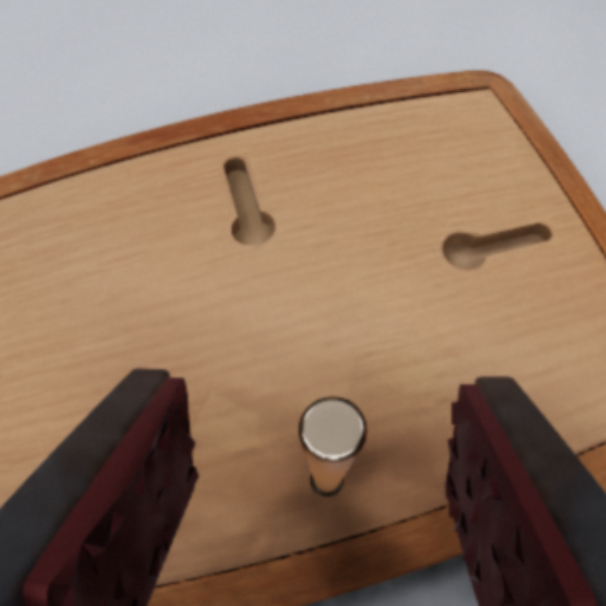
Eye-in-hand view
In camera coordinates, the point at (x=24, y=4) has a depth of 237 millimeters.
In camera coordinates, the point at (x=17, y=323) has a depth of 114 millimeters.
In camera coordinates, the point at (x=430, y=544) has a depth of 88 millimeters.
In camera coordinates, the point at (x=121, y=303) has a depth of 115 millimeters.
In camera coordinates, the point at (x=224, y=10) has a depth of 213 millimeters.
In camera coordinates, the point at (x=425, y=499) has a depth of 92 millimeters.
